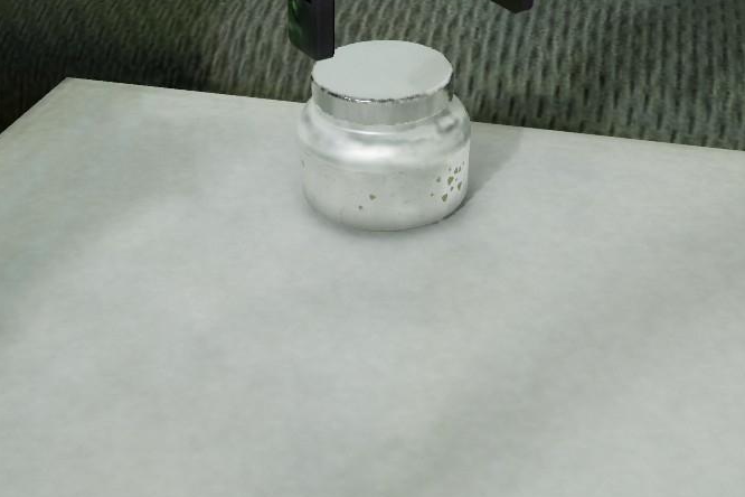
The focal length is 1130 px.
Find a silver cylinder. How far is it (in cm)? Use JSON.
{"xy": [354, 96], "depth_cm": 48.1}
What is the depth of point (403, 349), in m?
0.44
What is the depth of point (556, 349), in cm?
43.4
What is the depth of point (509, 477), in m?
0.38
